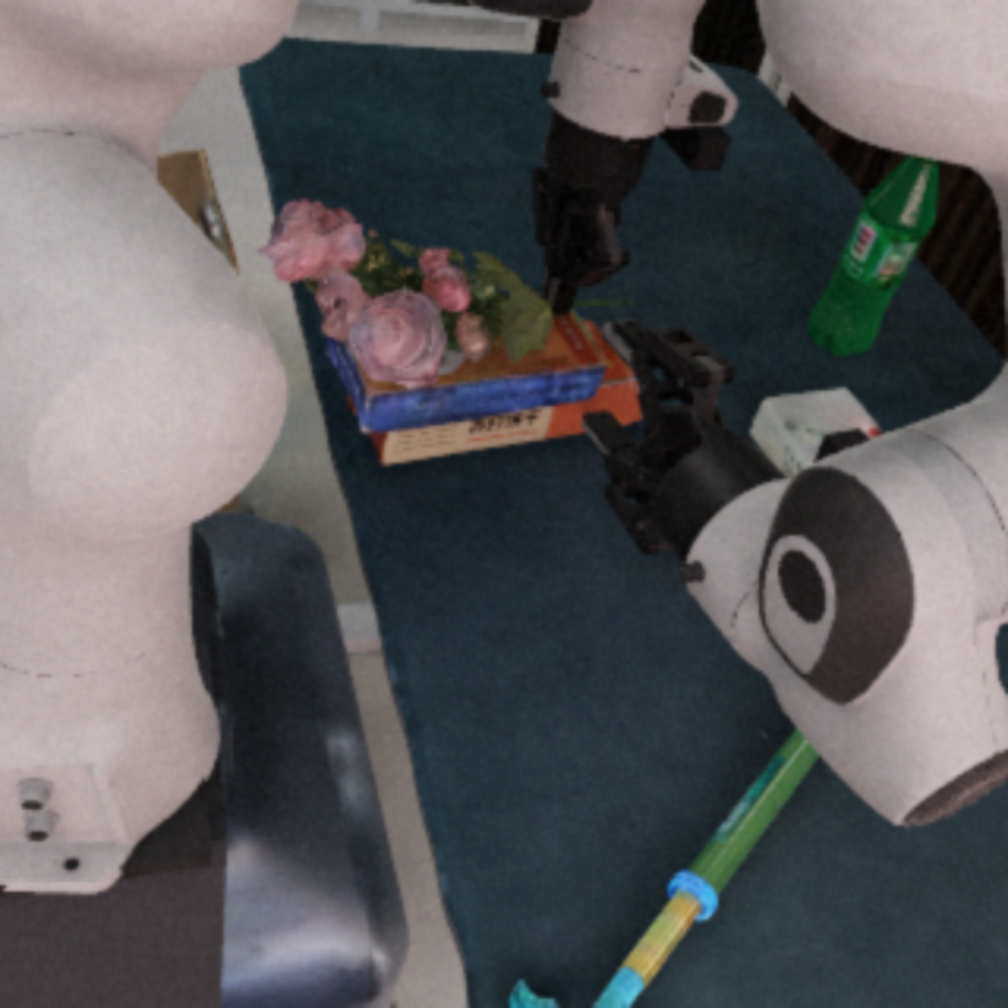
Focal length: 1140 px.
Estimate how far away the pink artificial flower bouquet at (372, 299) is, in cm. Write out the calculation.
Actual size ~ 20.5 cm
Edges: (274, 269), (544, 351)
Size in pixels = sqrt((544 - 274)**2 + (351 - 269)**2) = 282 px
Depth = focal length * actual size / size in pixels = 1140 * 20.5 / 282 = 82.9 cm
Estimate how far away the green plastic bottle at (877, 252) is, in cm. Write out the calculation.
Actual size ~ 5.8 cm
Edges: (850, 238), (906, 267)
Size in pixels = sqrt((906 - 850)**2 + (267 - 238)**2) = 63 px
Depth = focal length * actual size / size in pixels = 1140 * 5.8 / 63 = 105.0 cm
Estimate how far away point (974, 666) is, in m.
0.472
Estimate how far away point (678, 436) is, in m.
0.650
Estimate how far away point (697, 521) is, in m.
0.605
